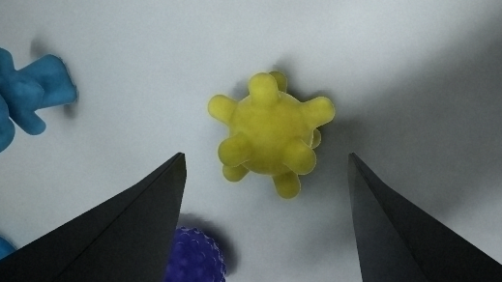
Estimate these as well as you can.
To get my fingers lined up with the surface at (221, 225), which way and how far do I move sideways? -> 52 mm left.
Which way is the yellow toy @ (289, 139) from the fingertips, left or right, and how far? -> 10 mm right.
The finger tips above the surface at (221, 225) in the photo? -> Yes.
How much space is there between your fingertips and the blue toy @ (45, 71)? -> 226 mm.
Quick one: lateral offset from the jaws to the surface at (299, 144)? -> 15 mm right.
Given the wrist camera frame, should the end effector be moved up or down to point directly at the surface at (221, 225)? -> Down.
